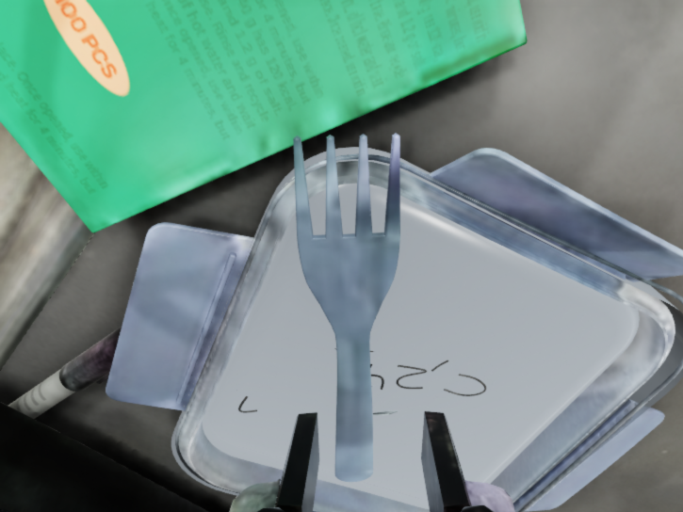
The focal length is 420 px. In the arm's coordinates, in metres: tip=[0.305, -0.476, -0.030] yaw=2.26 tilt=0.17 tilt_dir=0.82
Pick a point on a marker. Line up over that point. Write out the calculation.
Marker: pixel (30, 401)
Where the gripper would land: (368, 388)
Error right in the picture ≈ -0.136 m
Error up in the picture ≈ -0.010 m
Picture right, in the arm's axes = (cos(yaw), sin(yaw)) = (cos(2.26), sin(2.26)) = (-0.636, 0.772)
Picture up, in the arm's axes = (-sin(yaw), cos(yaw)) = (-0.772, -0.636)
Move = error right × picture right + error up × picture up = -0.136 × (-0.636, 0.772) + (-0.010) × (-0.772, -0.636) = (0.094, -0.099) m
Target = tip + move = (0.305, -0.476) + (0.094, -0.099) = (0.399, -0.575) m
Distance to move = √(0.094² + (-0.099)²) = 0.137 m
Lined up already (within 0.02 m)? 0.137 ≥ 0.02, so no
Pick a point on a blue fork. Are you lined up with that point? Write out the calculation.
Blue fork: pixel (361, 256)
Where the gripper would land: (368, 388)
Error right in the picture ≈ -0.002 m
Error up in the picture ≈ 0.060 m
Picture right, in the arm's axes = (cos(yaw), sin(yaw)) = (cos(2.26), sin(2.26)) = (-0.636, 0.772)
Picture up, in the arm's axes = (-sin(yaw), cos(yaw)) = (-0.772, -0.636)
Move = error right × picture right + error up × picture up = -0.002 × (-0.636, 0.772) + 0.060 × (-0.772, -0.636) = (-0.045, -0.040) m
Target = tip + move = (0.305, -0.476) + (-0.045, -0.040) = (0.260, -0.516) m
Distance to move = √((-0.045)² + (-0.040)²) = 0.060 m
Lined up (within 0.02 m)? 0.060 ≥ 0.02, so no
